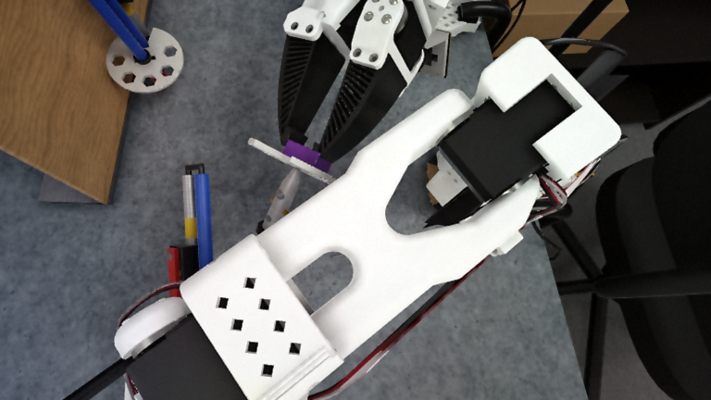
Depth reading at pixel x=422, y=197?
about 38 cm

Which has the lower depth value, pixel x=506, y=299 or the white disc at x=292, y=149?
the white disc at x=292, y=149

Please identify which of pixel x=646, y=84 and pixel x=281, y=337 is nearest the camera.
pixel x=281, y=337

